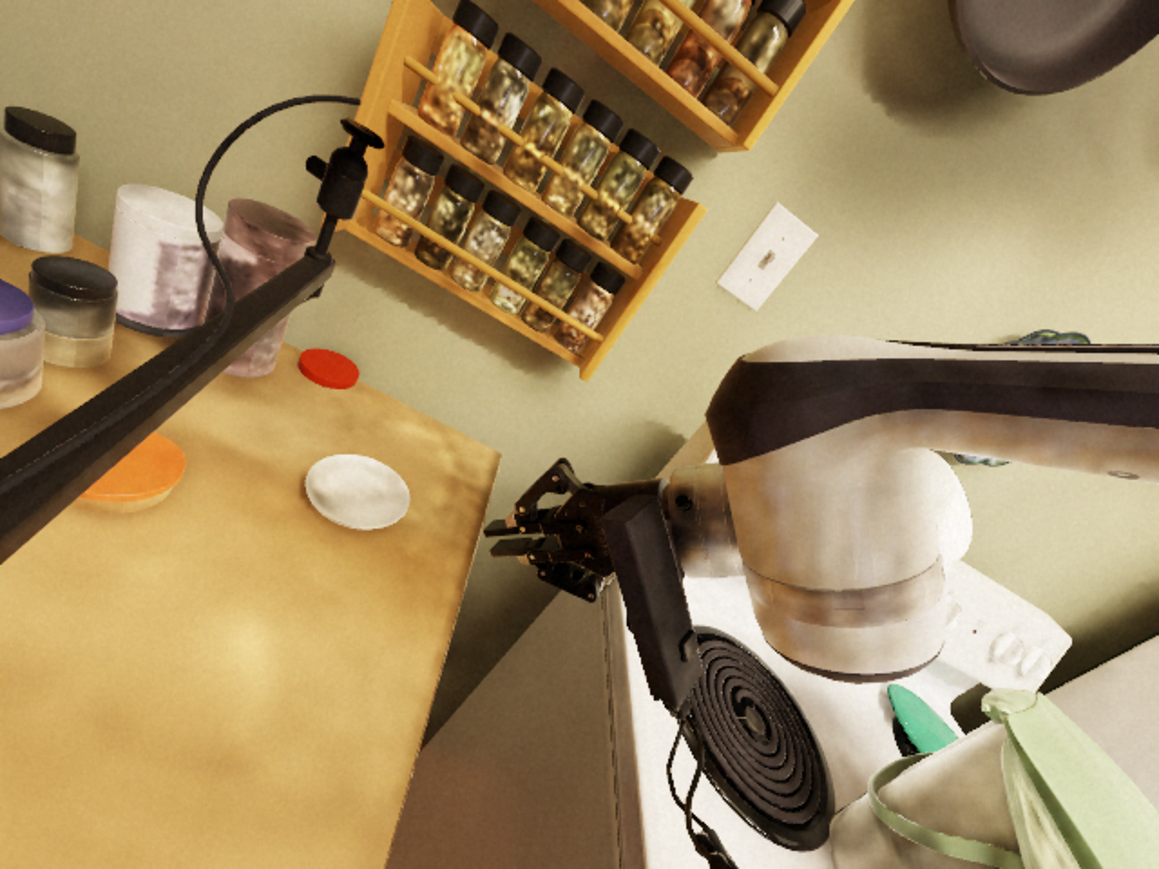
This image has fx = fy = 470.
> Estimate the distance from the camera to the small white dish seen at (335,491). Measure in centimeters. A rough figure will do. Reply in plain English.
Somewhere near 48 cm.
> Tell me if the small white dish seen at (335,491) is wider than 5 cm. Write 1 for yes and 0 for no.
1
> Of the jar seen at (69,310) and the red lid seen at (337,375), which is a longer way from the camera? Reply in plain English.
I'd go with the red lid.
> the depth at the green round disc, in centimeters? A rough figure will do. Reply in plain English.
Looks like 78 cm.
